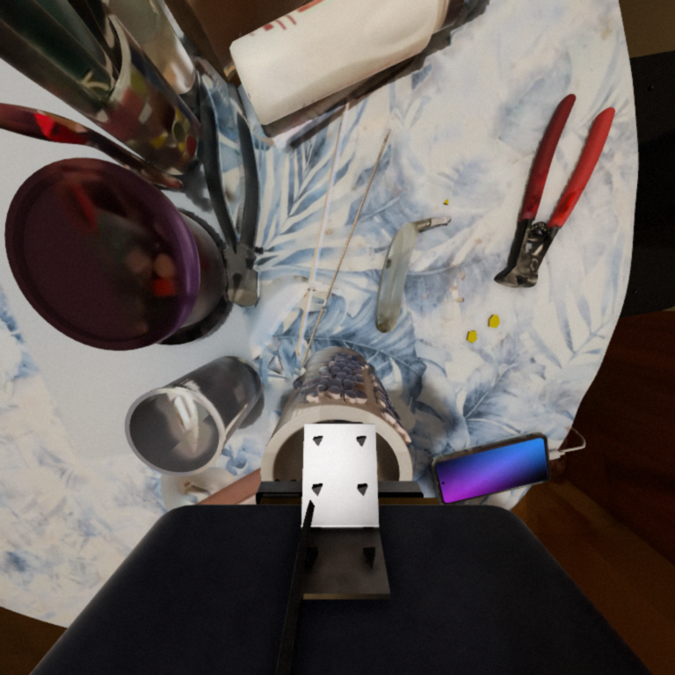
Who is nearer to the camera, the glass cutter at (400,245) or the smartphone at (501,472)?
The glass cutter
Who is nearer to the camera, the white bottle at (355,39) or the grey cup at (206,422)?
The white bottle
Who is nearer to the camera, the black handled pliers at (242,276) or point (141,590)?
Point (141,590)
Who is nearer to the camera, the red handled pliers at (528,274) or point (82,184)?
Point (82,184)
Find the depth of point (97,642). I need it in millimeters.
Approx. 54 mm
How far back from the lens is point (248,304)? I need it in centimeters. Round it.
Approx. 25 cm
